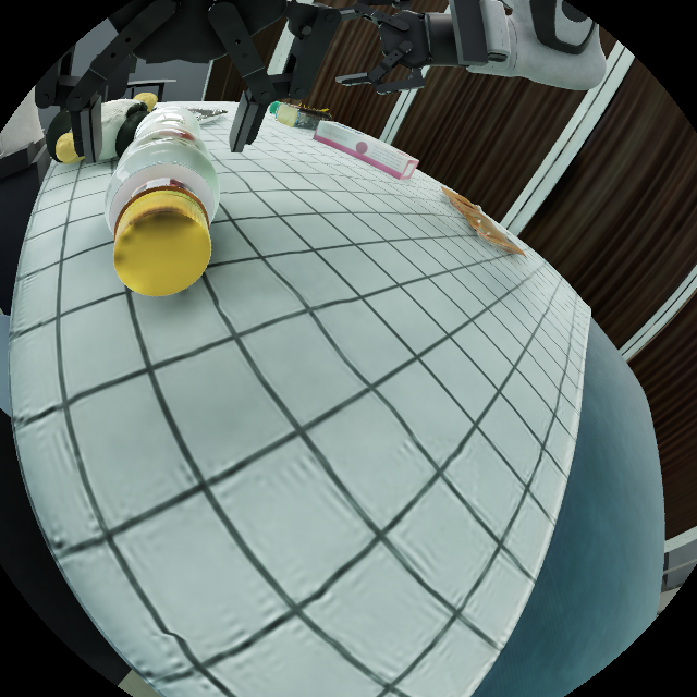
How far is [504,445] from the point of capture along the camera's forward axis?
12.5 cm

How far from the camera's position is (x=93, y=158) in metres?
0.082

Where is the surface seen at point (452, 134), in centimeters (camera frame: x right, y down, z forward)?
(26.1, -53.6, 53.1)

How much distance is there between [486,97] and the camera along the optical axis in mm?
423

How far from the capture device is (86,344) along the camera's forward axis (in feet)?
0.250

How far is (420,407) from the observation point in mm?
119

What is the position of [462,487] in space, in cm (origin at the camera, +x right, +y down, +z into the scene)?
(4.7, 5.8, 10.1)

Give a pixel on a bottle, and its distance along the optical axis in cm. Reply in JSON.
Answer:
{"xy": [155, 167], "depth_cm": 7.7}

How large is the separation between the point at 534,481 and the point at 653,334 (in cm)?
71.0

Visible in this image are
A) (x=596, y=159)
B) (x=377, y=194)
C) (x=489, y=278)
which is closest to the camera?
(x=489, y=278)

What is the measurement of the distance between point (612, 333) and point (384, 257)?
0.707 m

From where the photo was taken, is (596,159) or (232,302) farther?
(596,159)

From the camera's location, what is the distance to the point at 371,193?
28.9 cm

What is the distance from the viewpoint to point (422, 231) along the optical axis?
26.3 centimetres

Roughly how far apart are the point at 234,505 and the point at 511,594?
0.387ft

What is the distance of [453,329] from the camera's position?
17.0 cm

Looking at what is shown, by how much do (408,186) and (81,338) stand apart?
443 millimetres

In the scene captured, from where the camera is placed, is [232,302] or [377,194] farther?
[377,194]
